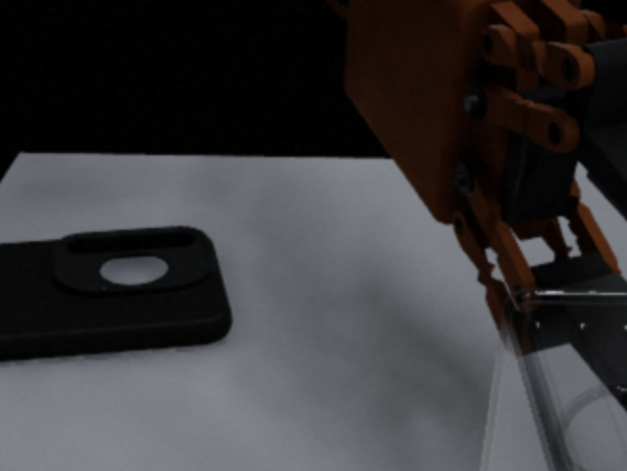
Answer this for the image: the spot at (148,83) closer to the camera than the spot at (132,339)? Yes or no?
No.
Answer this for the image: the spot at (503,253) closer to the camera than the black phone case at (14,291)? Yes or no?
Yes.
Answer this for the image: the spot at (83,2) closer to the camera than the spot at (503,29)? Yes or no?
No.
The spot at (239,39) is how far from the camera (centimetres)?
Around 143 centimeters.
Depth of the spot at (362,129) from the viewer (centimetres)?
Around 150 centimeters.
